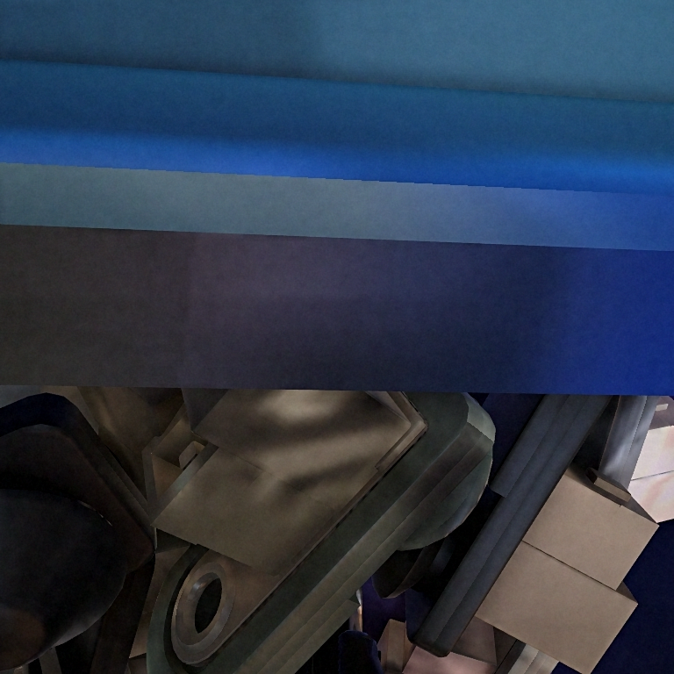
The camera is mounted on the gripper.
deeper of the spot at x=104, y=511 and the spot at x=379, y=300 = the spot at x=104, y=511
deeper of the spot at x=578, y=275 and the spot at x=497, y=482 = the spot at x=497, y=482
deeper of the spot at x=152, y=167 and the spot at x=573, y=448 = the spot at x=573, y=448
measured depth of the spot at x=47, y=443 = 0.052 metres
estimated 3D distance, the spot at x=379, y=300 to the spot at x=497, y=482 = 0.051 metres
